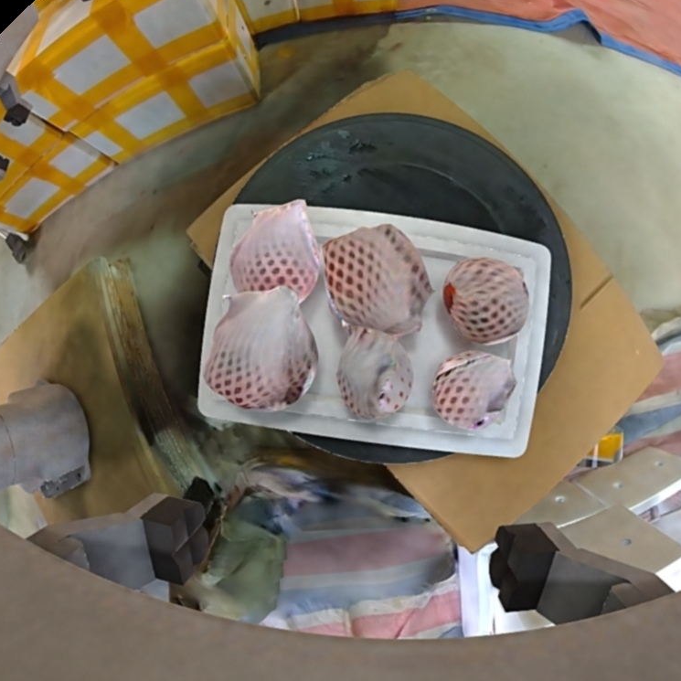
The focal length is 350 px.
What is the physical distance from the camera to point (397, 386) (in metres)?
0.26

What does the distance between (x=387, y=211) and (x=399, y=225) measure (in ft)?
0.11

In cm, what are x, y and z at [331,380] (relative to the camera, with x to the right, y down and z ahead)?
(-0.9, 3.7, 32.4)

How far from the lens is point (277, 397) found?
27.5 centimetres

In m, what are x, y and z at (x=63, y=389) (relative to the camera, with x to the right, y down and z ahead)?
(-0.436, 0.060, 0.432)

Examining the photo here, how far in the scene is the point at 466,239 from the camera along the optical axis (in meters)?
0.32

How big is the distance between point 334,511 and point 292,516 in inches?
2.81

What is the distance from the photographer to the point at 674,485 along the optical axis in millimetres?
333

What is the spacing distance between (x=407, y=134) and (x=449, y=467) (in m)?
0.37

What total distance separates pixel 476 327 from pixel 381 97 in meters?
0.33

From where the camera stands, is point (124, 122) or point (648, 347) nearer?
point (648, 347)

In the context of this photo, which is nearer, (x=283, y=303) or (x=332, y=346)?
(x=283, y=303)

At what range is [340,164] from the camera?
349mm

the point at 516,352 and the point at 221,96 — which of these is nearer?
the point at 516,352

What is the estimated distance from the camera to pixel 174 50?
0.38 m

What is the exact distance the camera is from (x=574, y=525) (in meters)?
0.34

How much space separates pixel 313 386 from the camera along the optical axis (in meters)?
0.33
